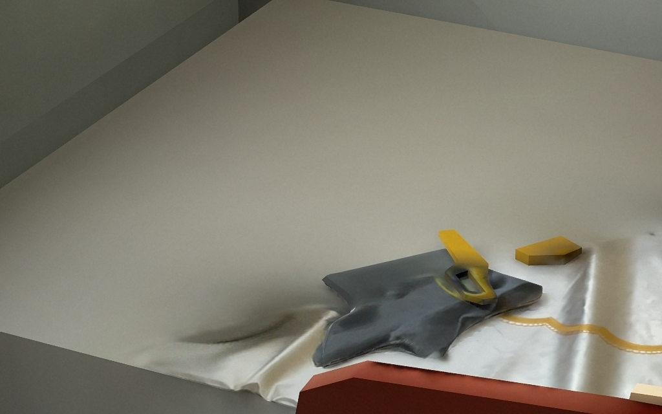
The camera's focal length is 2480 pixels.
What's the z-distance of the point at column 467, row 279 from the camera?
Answer:
2.46 m
What's the distance from my viewpoint to the small yellow block near column 561, row 248?
Answer:
2.54 m
i need the depth for the dark grey rag near column 392, row 297
Answer:
2.42 m
What distance separates the point at column 465, row 325 from the camera?
Answer:
2.40 m
How far is the point at column 657, row 411 from where the picture was taken?
Answer:
1.75 m
I'd like the distance from the camera to the point at column 465, row 252.
Answer:
2.50 m
